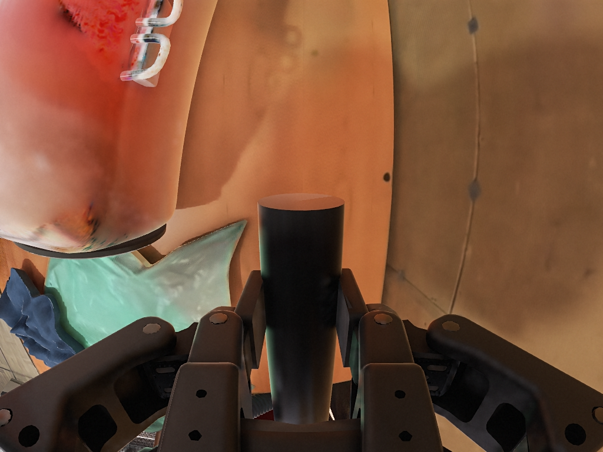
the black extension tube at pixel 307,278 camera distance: 90 millimeters
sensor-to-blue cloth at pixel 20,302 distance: 215 millimeters
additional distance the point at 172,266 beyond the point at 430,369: 191 millimeters
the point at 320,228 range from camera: 86 millimeters
